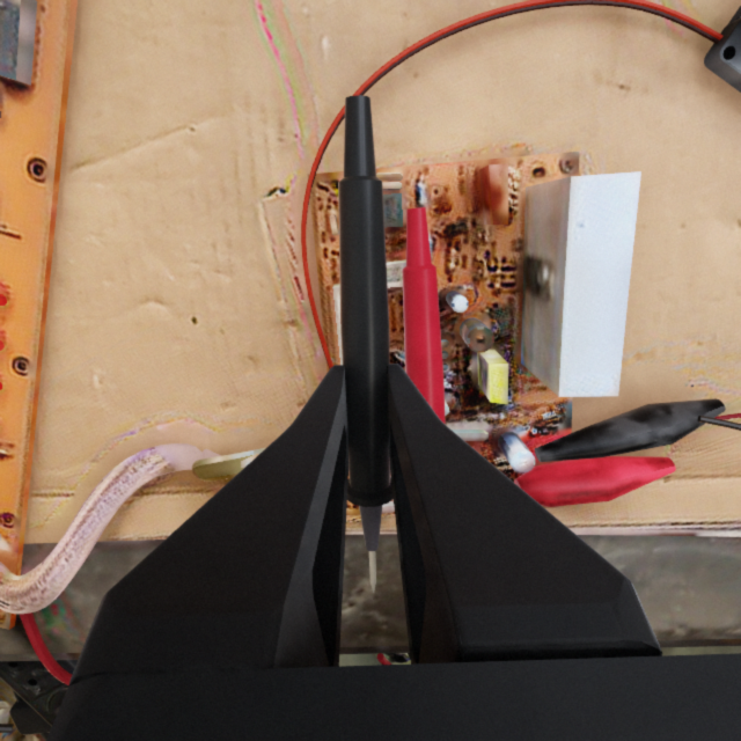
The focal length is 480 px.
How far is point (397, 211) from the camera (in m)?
0.136
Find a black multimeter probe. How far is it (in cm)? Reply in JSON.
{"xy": [365, 386], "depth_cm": 11.3}
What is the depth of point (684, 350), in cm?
15.6
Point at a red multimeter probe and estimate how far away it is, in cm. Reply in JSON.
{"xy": [418, 354], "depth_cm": 13.9}
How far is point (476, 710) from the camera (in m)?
0.041
